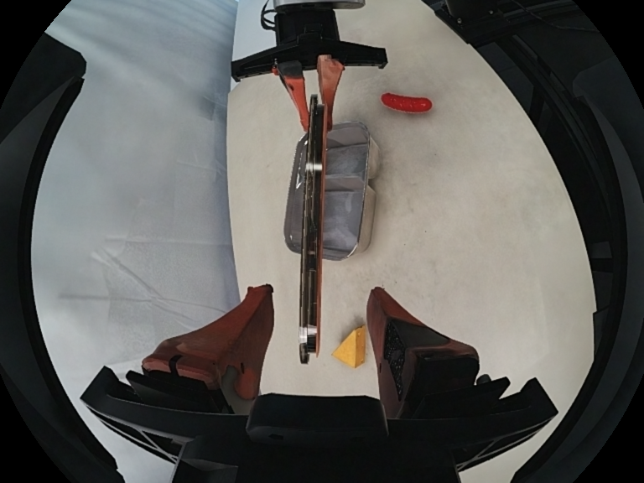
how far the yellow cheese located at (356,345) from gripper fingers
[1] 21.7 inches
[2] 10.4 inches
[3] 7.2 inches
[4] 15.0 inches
[2]
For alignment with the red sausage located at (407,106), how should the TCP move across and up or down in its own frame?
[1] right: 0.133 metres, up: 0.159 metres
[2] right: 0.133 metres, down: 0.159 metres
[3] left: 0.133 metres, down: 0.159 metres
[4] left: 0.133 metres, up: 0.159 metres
[1]
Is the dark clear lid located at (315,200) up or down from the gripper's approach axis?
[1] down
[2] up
[2]
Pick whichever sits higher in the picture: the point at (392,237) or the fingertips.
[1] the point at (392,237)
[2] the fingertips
[1]
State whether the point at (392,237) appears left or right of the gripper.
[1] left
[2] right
[2]
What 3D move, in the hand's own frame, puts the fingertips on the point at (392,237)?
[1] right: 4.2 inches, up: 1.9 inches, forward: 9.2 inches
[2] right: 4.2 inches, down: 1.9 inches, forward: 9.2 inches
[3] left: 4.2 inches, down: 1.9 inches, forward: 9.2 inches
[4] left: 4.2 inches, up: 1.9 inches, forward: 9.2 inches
[2]
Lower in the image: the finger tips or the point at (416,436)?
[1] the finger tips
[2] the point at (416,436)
[2]
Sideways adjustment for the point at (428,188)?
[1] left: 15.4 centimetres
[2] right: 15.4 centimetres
[2]
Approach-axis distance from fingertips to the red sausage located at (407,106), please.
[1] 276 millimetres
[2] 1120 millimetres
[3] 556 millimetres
[1]
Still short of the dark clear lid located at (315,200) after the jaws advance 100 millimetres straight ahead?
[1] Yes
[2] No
[2]
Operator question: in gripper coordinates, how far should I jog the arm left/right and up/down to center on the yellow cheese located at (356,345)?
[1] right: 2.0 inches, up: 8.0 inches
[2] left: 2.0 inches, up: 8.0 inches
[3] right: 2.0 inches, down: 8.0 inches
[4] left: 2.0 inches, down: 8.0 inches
[3]
